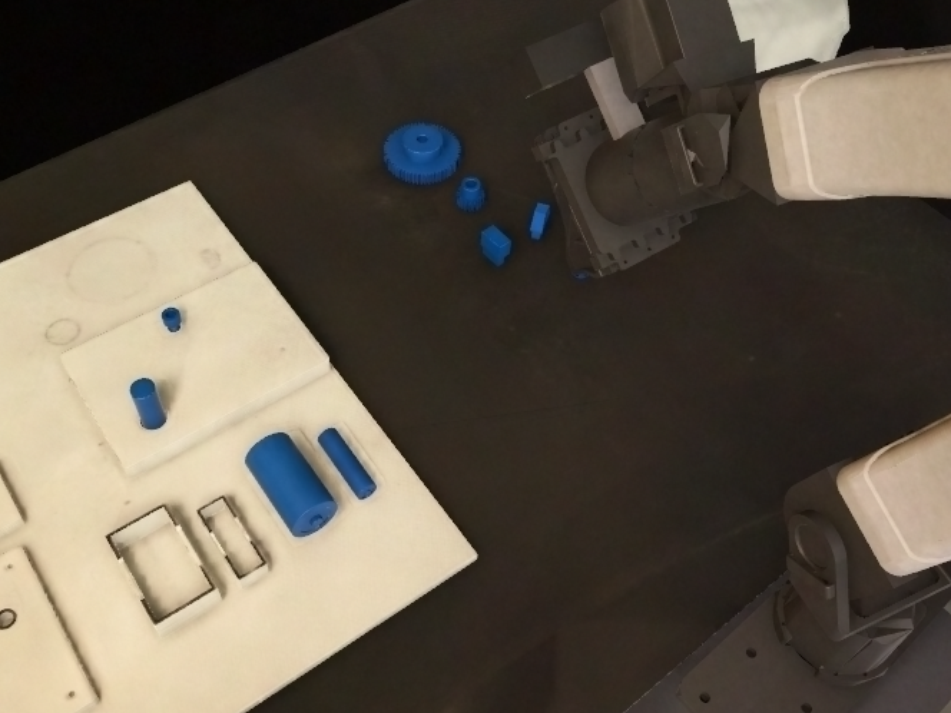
Width across the large blue gear at x=441, y=155, please. I need it in centimetres. Reply in plain English.

The width of the large blue gear at x=441, y=155 is 6.2 centimetres.

Next: the large blue gear at x=441, y=155 or the thin blue rod at x=338, y=460, which is closer to the camera? Reply in plain English.

When the large blue gear at x=441, y=155 and the thin blue rod at x=338, y=460 are compared by distance to the camera, the closer is the thin blue rod.

